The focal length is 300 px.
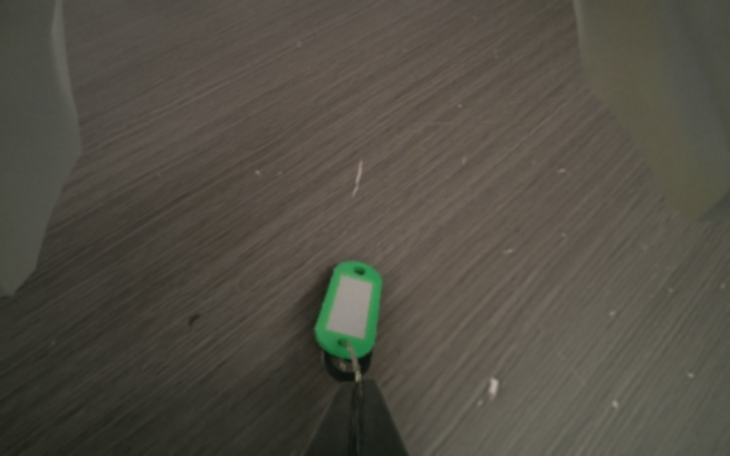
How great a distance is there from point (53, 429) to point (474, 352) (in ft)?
0.563

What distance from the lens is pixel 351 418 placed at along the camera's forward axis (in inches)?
2.78

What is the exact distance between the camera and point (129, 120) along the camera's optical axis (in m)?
0.186

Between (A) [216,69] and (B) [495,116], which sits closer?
(B) [495,116]

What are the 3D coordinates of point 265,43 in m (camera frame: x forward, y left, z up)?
(0.216, 0.072, 0.134)

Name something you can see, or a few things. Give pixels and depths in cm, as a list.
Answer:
- key (347, 304): 11.9 cm

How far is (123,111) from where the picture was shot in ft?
0.619

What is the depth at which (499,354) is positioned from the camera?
12.7cm

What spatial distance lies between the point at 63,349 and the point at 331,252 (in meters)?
0.123

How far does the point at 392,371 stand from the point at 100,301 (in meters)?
0.138

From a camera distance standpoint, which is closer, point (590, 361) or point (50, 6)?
point (50, 6)

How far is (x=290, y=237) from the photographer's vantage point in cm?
15.1

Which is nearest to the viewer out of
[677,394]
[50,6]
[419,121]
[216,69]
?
[50,6]

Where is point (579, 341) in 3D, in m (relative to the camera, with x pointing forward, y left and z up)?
(0.128, -0.093, -0.049)

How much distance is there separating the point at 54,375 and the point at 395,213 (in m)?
0.165

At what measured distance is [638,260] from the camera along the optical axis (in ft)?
0.471

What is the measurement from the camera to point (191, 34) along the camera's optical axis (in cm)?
22.2

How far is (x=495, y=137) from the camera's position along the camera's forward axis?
0.177m
